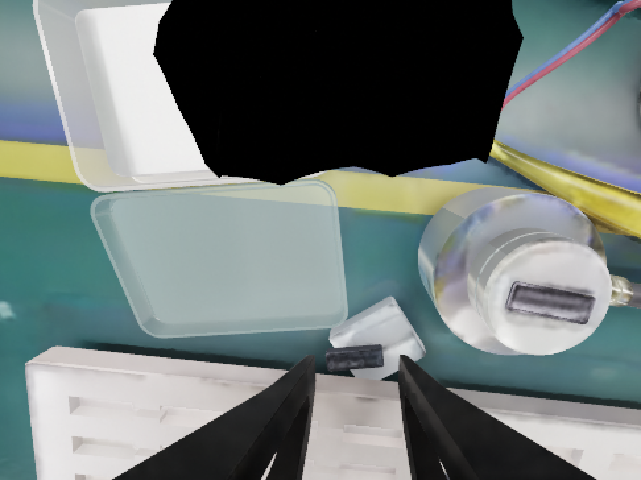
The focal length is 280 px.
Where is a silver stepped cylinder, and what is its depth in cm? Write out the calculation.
Location: (521, 234)
Opposite edges: (569, 203), (569, 347)
Size in pixels = 347 - 203 = 144 px
Actual size ≈ 4.5 cm
Distance from the camera = focal length · actual size / size in pixels = 280 · 4.5 / 144 = 8.8 cm
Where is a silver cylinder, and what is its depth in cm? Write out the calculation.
Location: (555, 306)
Opposite edges: (509, 294), (592, 311)
Size in pixels = √((592 - 509)² + (311 - 294)²) = 85 px
Actual size ≈ 2.5 cm
Distance from the camera = focal length · actual size / size in pixels = 280 · 2.5 / 85 = 8.2 cm
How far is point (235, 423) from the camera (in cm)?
6.0
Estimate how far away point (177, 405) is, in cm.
11.6
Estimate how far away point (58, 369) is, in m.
0.114
